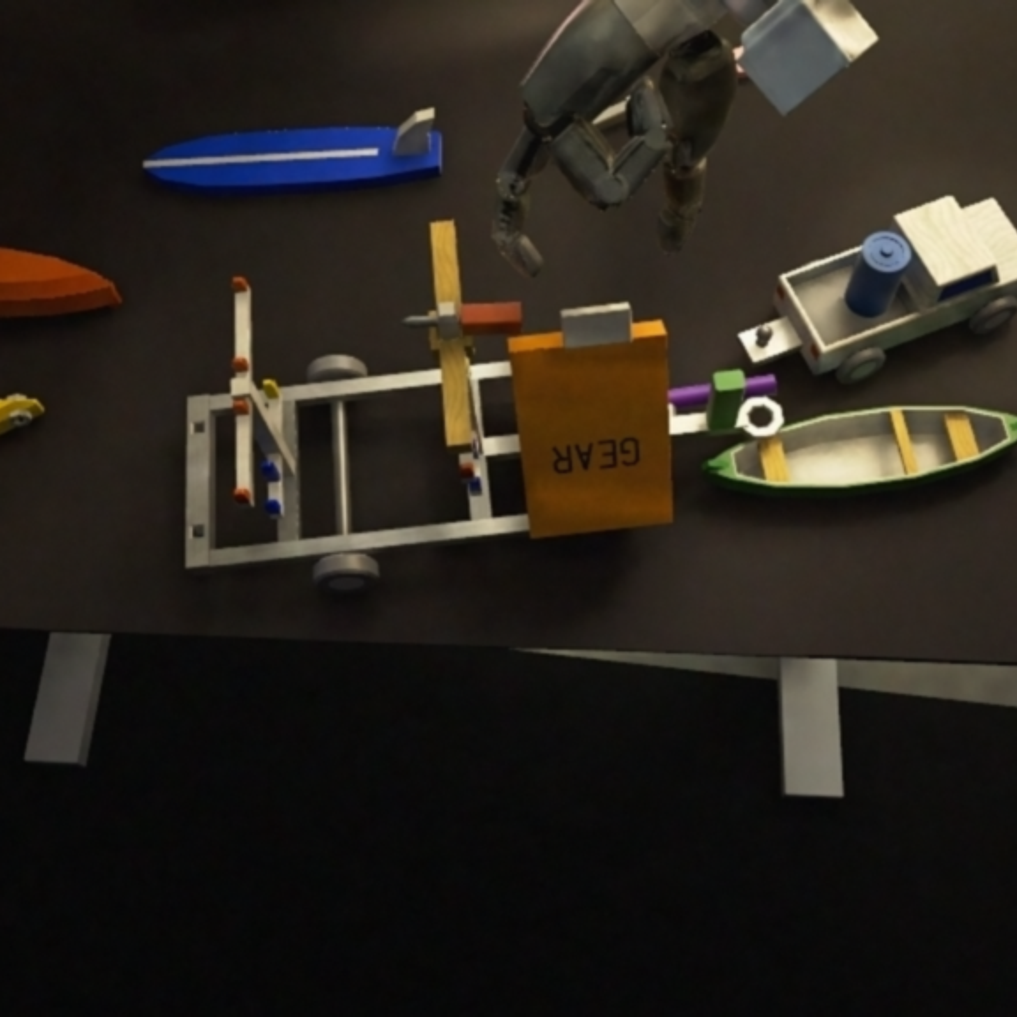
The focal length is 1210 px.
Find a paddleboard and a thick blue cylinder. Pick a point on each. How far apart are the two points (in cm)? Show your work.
Paddleboard: pixel (346, 154), depth ≈ 97.3 cm
Thick blue cylinder: pixel (892, 258), depth ≈ 81.7 cm
Difference across the image ≈ 40.8 cm
Depth difference = 97.3 − 81.7 = 15.6 cm
Straight-line distance = √(difference across the image² + depth difference²) = √(40.8² + 15.6²) = 43.7 cm
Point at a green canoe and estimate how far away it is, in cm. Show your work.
Position in the image: (837, 472)
Edges: (865, 409), (876, 492)
Span in pixels = √((876 − 865)² + (492 − 409)²) = 84 px
True span ≈ 6.0 cm
Depth = focal length × true span ÷ span in pixels = 1210 × 6.0 ÷ 84 = 86.4 cm
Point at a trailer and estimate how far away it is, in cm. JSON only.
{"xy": [574, 384], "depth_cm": 71.5}
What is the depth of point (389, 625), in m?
0.831
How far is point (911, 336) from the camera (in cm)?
87.1
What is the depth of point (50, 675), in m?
1.575
